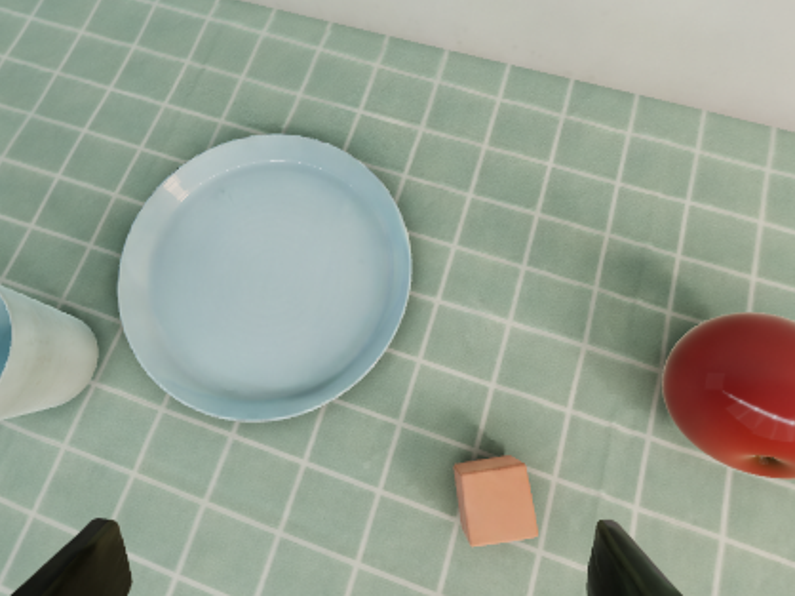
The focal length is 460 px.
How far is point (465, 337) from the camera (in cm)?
29.0
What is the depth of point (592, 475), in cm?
26.7
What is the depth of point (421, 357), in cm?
28.9
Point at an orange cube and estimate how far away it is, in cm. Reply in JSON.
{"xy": [503, 499], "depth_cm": 23.5}
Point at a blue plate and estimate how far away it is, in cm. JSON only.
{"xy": [265, 334], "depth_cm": 29.0}
